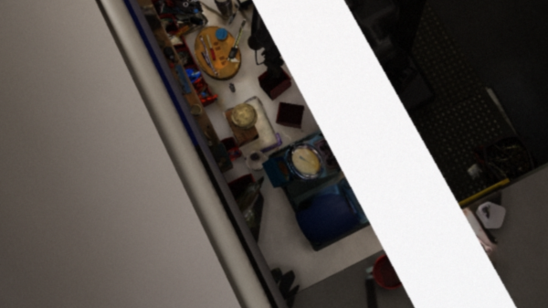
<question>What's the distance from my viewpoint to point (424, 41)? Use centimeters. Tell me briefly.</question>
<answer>The distance from the camera to point (424, 41) is 488 centimetres.</answer>
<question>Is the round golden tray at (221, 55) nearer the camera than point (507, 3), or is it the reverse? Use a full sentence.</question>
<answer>Of the round golden tray at (221, 55) and point (507, 3), the lower depth value goes to the round golden tray at (221, 55).</answer>
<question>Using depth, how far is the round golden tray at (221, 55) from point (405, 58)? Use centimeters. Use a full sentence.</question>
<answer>Measured point to point, the round golden tray at (221, 55) and point (405, 58) are 98 centimetres apart.</answer>
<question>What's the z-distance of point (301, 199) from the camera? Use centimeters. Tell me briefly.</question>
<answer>Measured from the camera, point (301, 199) is 371 centimetres away.</answer>
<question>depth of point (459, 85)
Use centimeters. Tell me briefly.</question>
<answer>The photo places point (459, 85) at a depth of 480 centimetres.</answer>
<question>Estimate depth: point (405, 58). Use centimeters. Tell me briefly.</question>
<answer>The depth at point (405, 58) is 350 centimetres.</answer>
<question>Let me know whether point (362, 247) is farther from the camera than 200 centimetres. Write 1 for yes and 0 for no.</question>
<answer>1</answer>
